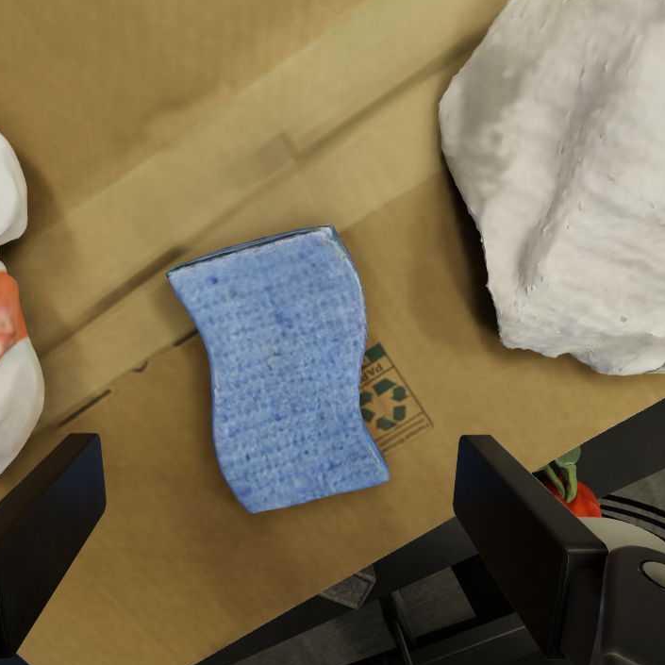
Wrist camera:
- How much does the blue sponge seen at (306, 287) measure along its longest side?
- close to 111 mm
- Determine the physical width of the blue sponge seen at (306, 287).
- It measures about 64 mm.
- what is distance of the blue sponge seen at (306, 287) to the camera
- Roughly 152 mm.
